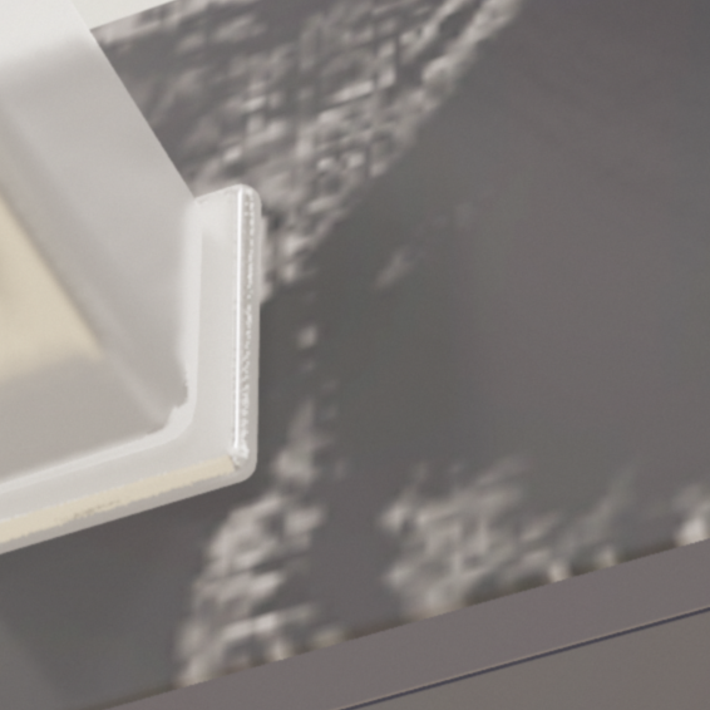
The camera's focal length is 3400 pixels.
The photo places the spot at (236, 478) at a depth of 385 mm.
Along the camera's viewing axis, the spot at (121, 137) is 389 mm out.
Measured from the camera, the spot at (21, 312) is 371 mm away.
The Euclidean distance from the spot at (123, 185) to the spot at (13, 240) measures 25 mm.
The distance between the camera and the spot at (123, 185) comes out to 385 mm.
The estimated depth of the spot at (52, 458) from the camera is 388 mm.
